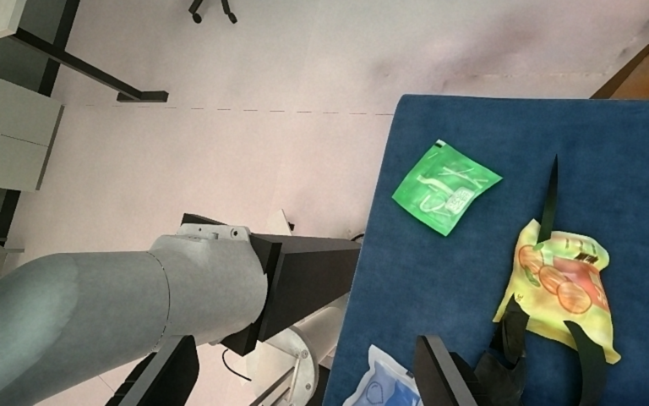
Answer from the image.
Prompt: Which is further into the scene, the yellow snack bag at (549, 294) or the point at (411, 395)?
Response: the point at (411, 395)

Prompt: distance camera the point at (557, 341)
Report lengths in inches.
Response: 9.7 inches

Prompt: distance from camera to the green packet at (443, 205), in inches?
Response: 11.7 inches

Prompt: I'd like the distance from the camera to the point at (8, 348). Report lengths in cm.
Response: 15.7 centimeters

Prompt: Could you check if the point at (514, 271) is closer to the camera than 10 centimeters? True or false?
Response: false

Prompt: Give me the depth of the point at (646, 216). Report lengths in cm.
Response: 23.6 centimeters

